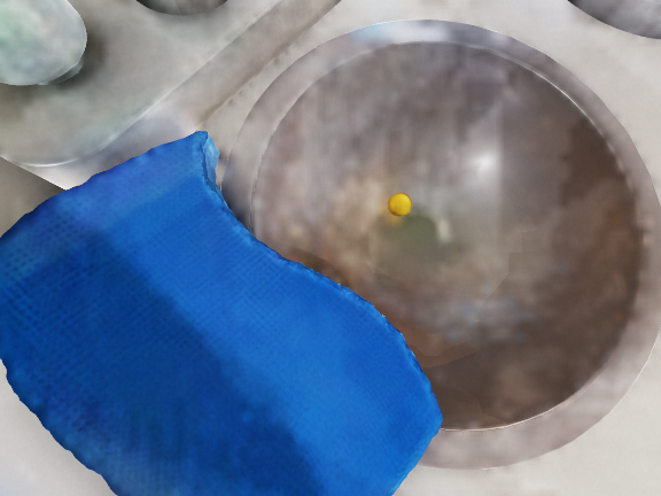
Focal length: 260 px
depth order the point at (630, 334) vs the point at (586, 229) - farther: The point at (586, 229).
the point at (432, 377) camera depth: 10.4 centimeters.
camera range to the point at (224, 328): 6.5 centimeters.
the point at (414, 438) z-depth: 6.1 centimeters.
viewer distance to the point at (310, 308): 6.8 centimeters.
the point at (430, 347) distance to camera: 12.0 centimeters.
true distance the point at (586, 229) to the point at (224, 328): 14.9 centimeters.
